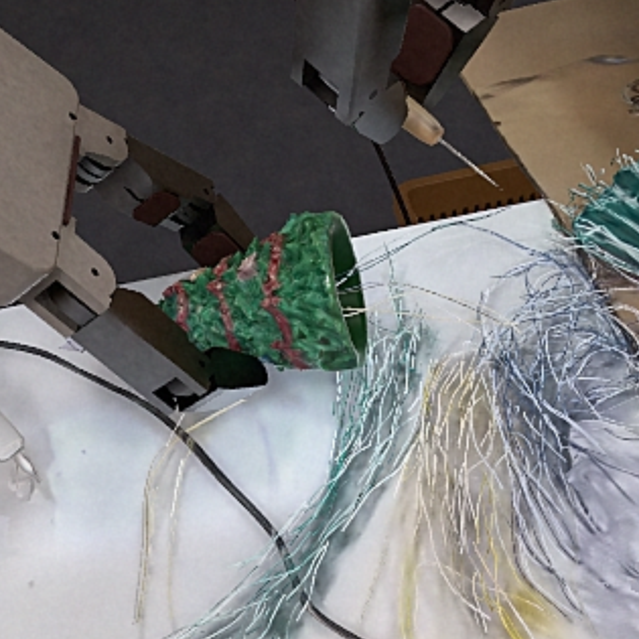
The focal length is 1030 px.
Q1. How far into the scene is the green tree figurine located at 315,274, counting from the camera? Use cm. Roughly is fine. Don't use digits.
A1. sixty centimetres

Q2. How far into the scene is the spot at pixel 508,461, counting from the camera? Use cm. Roughly is fine. Don't use digits.
A2. sixty-one centimetres

Q3. How far into the scene is the spot at pixel 242,313, counting from the camera? Use cm. Roughly is fine. Don't use digits.
A3. sixty-three centimetres

